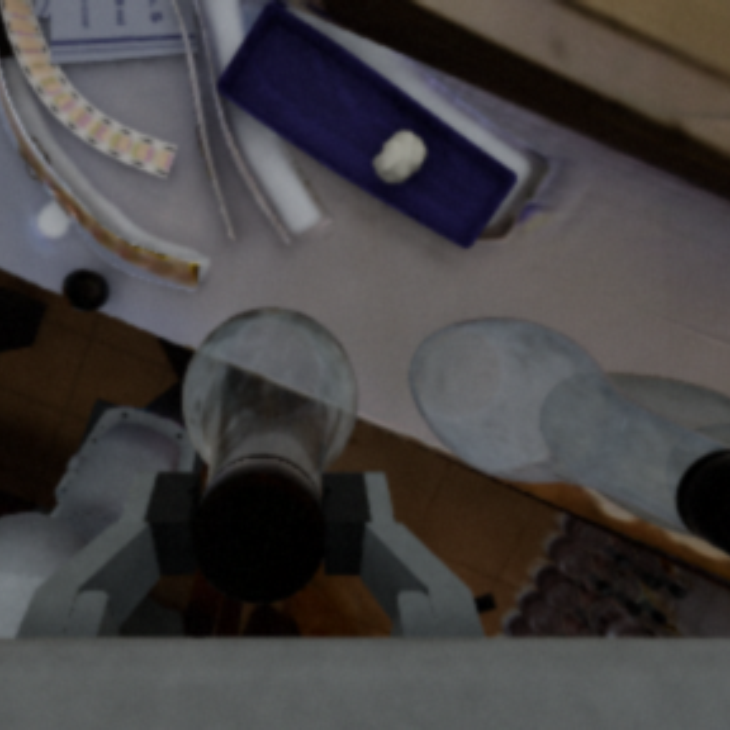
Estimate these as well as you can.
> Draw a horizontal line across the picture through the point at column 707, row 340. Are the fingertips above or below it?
below
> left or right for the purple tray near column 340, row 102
right
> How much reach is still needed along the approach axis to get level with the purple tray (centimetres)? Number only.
36.1
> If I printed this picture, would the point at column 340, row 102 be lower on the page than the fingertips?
no
